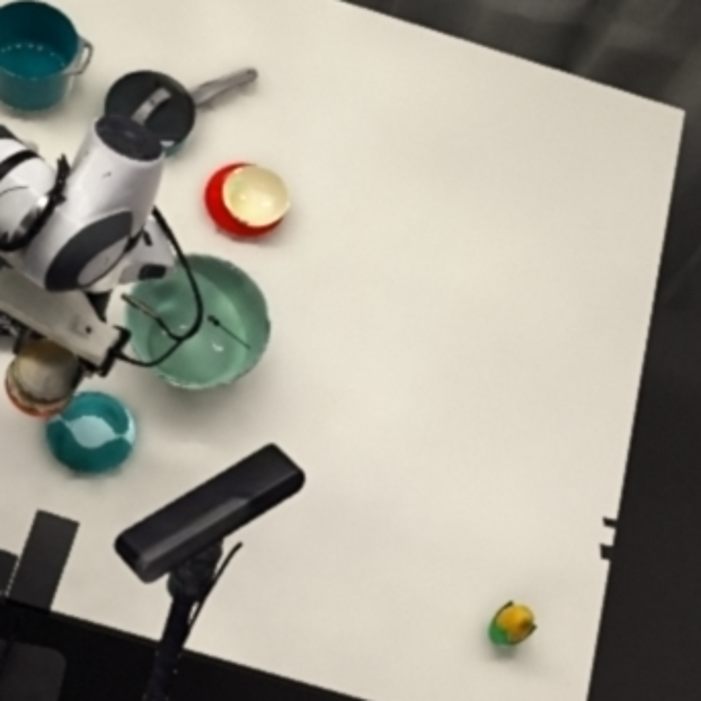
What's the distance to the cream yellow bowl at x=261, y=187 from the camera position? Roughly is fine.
211 cm
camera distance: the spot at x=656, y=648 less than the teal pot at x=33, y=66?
no
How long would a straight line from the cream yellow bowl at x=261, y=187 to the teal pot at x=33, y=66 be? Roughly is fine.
32 cm
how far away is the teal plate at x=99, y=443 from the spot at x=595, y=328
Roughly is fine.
65 cm
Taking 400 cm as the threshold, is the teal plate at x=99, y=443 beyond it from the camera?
no
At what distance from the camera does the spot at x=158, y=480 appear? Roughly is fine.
193 cm
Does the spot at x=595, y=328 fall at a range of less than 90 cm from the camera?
no
